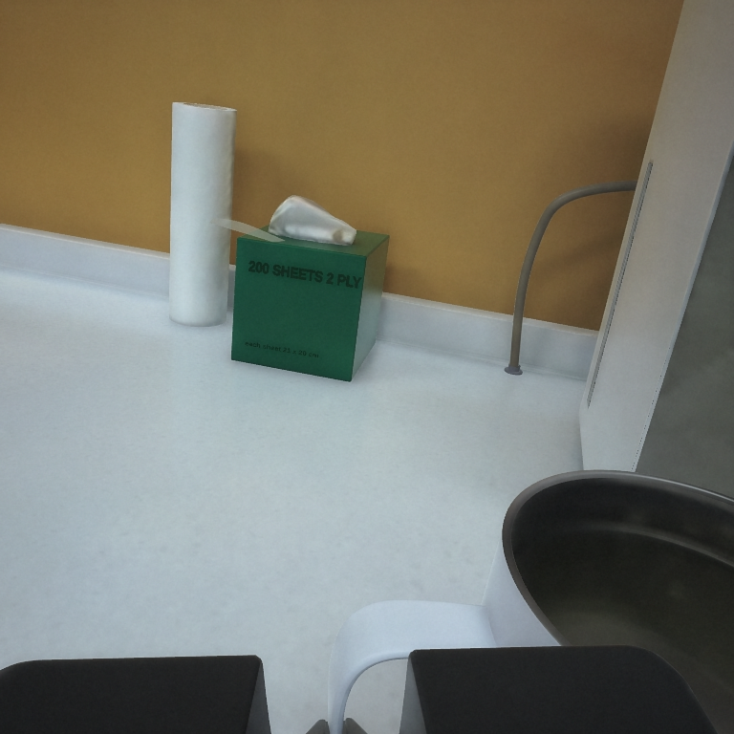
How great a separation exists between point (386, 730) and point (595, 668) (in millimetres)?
255

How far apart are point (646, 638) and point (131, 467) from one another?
0.338m

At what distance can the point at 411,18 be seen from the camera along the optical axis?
613 mm

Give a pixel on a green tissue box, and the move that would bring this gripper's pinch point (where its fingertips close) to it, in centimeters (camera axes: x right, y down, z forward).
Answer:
(285, 271), offset (-6.4, -16.5, 42.3)

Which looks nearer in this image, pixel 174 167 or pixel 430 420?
pixel 430 420

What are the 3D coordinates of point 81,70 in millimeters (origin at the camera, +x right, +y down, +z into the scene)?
(-310, -323, 713)

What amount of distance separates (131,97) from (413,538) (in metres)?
0.580

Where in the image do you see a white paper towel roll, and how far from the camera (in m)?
(196, 149), 0.615 m

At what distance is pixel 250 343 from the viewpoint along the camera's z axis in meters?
0.601

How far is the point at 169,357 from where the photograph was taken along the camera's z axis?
1.969 ft

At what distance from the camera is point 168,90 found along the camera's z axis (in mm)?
696

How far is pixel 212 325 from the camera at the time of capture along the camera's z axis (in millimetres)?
691

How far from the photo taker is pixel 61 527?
362 millimetres

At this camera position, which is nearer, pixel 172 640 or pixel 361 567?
pixel 172 640

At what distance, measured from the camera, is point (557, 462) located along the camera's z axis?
1.637 feet

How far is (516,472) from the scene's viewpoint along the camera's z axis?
0.477 m

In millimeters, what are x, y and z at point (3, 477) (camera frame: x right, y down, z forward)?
(-221, 67, 399)

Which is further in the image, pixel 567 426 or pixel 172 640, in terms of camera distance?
pixel 567 426

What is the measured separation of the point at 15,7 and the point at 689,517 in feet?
2.726
